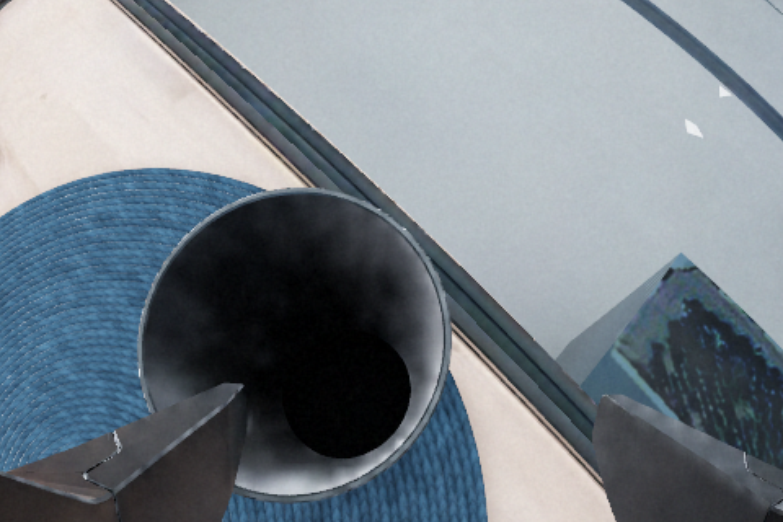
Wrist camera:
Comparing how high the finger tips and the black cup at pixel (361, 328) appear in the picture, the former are lower.
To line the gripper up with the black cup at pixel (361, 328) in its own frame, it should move 0.7 inches left and 1.3 inches down.
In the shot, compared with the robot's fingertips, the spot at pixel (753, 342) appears higher.
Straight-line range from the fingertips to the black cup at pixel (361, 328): 5.7 inches.
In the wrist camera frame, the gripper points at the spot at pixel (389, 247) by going up.
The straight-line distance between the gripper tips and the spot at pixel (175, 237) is 8.5 inches.
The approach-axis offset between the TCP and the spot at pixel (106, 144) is 8.7 inches.
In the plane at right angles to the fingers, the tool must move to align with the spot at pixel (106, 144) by 6.7 inches left and 1.9 inches up.
